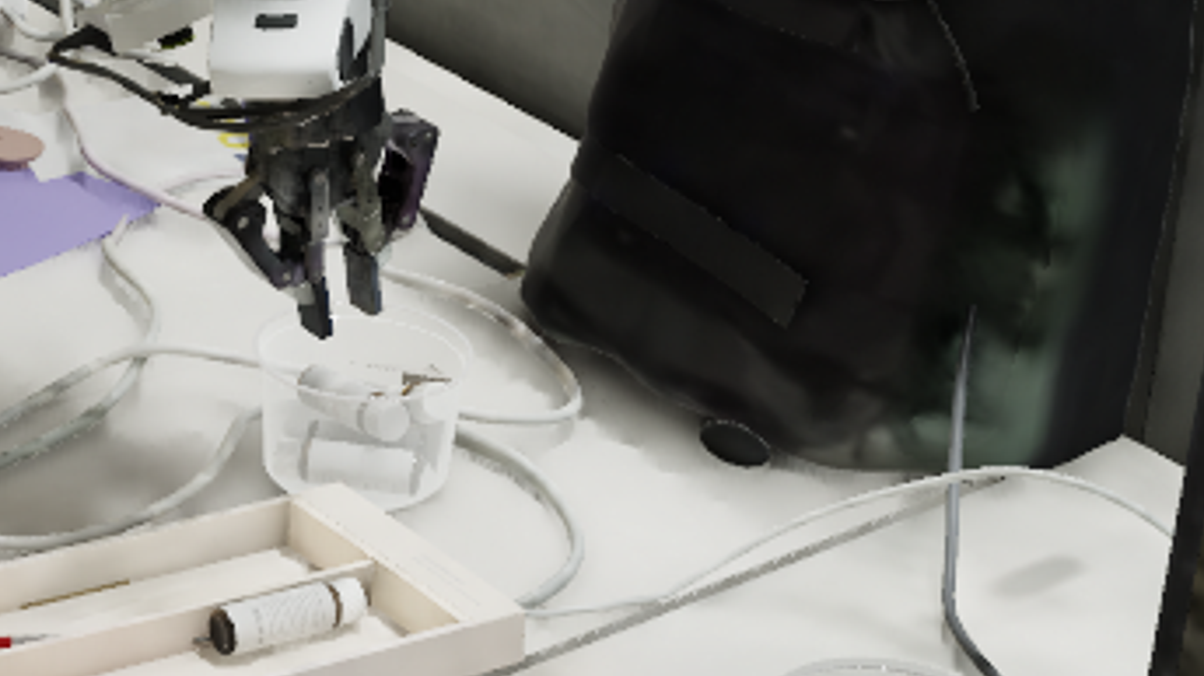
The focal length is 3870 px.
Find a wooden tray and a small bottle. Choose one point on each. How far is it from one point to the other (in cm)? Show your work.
Wooden tray: at (148, 667), depth ≈ 187.5 cm
Small bottle: at (316, 614), depth ≈ 189.8 cm
Offset across the image ≈ 8.3 cm
Depth offset = 189.8 - 187.5 = 2.3 cm
Total distance = √(offset across the image² + depth offset²) = √(8.3² + 2.3²) = 8.6 cm
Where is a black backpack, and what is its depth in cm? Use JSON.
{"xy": [789, 246], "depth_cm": 211.9}
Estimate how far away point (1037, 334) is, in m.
2.104
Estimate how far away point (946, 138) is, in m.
2.088
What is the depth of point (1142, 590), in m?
2.055
